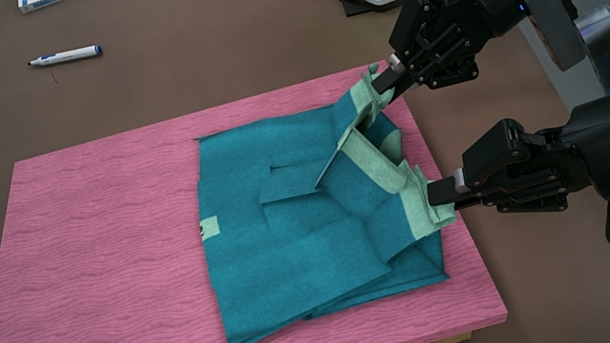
**Question:** what is distance of the point at (537, 51) to the camera
**Answer:** Depth: 182.6 centimeters.

**Question:** If you stretched a string from the teal cloth located at (320, 178) straight to the point at (17, 15), how long would it be?
**Answer:** approx 88.8 centimeters

**Question:** What's the camera-distance offset of the point at (17, 15) beyond the point at (120, 232)?
**Answer:** My estimate is 51.4 centimeters.

**Question:** What's the distance to the point at (502, 206) from the camera position?
**Answer:** About 47.3 centimeters from the camera.

**Question:** Determine whether the point at (137, 216) or the point at (291, 63) is closer to the camera.
**Answer:** The point at (137, 216) is closest.

**Question:** What's the z-distance of the teal cloth located at (320, 178) from the camera?
**Answer:** About 55.8 centimeters.

**Question:** The point at (427, 29) is how far from the camera?
**Answer:** Depth: 55.5 centimeters.

